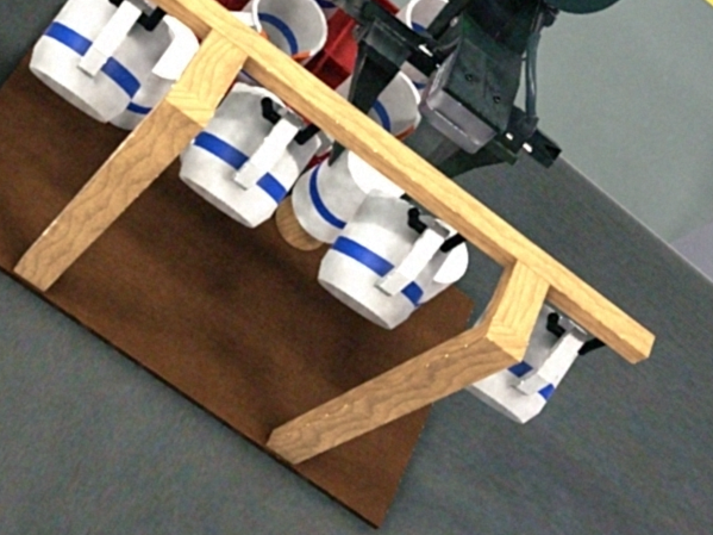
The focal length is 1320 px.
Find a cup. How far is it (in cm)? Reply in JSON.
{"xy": [80, 69], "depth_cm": 65.7}
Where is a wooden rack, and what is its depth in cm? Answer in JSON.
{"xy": [287, 387], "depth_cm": 83.8}
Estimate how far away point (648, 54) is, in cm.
245.8
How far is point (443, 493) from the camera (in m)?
0.874
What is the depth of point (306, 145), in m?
0.692
